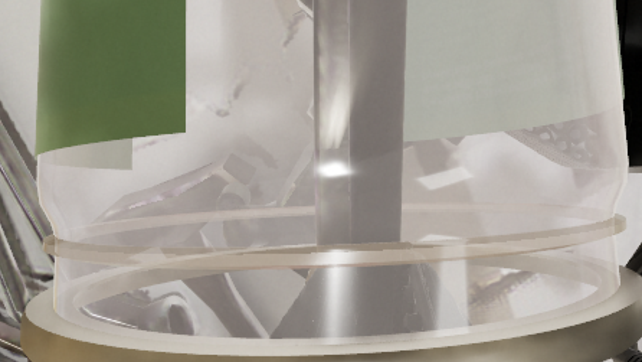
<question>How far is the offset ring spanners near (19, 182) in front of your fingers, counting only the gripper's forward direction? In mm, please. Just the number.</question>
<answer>120</answer>
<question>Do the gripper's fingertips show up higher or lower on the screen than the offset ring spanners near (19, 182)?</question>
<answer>lower</answer>
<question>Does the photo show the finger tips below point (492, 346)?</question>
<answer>no</answer>
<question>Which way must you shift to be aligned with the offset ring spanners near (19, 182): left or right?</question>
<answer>left</answer>
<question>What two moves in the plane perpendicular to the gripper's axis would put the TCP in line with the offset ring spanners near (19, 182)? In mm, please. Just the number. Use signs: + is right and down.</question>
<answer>(-144, 69)</answer>
